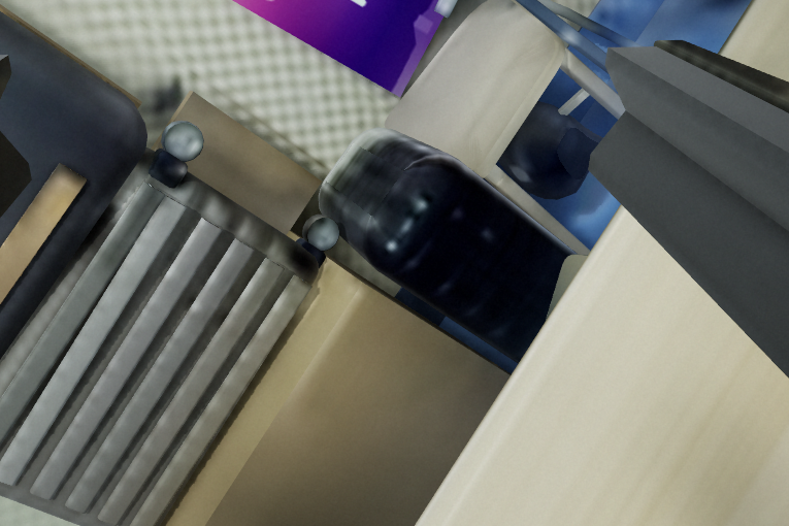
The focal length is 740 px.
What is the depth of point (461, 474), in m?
0.483
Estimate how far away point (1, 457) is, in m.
1.096
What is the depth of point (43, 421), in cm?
110.1
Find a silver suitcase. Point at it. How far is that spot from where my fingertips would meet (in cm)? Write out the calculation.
Where the fingertips would meet: at (310, 84), depth: about 13.1 cm
Silver suitcase: at (96, 357), depth: about 112.6 cm
Forward = object depth - fingertip depth = 112.6 - 13.1 = 99.5 cm
Right of the fingertips: about -34.3 cm
Down from the fingertips: about 24.1 cm
Total distance = sqrt(forward^2 + right^2 + down^2) = sqrt(99.5^2 + (-34.3)^2 + 24.1^2) = 108.0 cm
